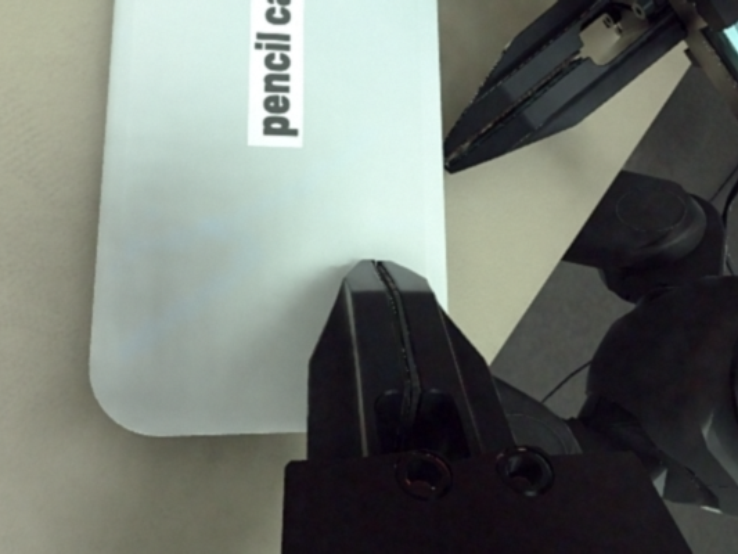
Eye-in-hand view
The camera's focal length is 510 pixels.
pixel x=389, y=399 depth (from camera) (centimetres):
8
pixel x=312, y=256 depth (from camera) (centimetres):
13
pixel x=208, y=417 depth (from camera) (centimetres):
12
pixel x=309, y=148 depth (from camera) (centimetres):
13
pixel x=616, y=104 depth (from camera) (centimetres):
23
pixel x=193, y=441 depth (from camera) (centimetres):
15
